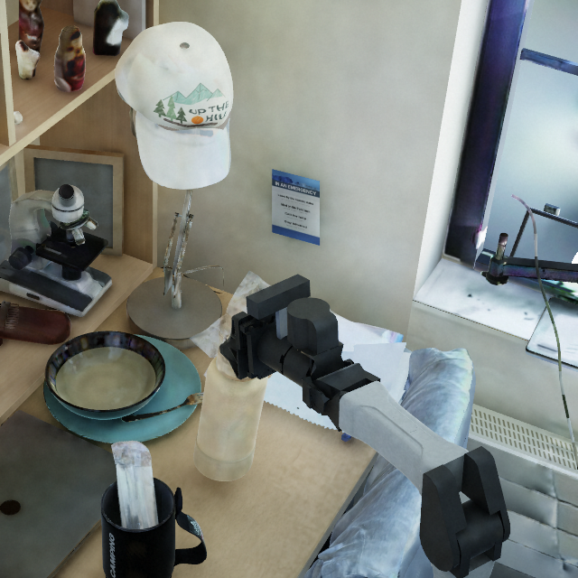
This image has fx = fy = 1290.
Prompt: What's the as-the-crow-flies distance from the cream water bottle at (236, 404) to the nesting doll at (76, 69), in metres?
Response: 0.58m.

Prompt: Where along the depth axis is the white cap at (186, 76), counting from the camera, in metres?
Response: 1.91m.

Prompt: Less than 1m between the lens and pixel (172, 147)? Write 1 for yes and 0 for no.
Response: 0

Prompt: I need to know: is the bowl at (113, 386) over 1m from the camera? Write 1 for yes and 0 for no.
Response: 1

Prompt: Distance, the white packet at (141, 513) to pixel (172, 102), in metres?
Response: 0.60m.

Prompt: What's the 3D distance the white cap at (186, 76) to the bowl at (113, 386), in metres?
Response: 0.58m.

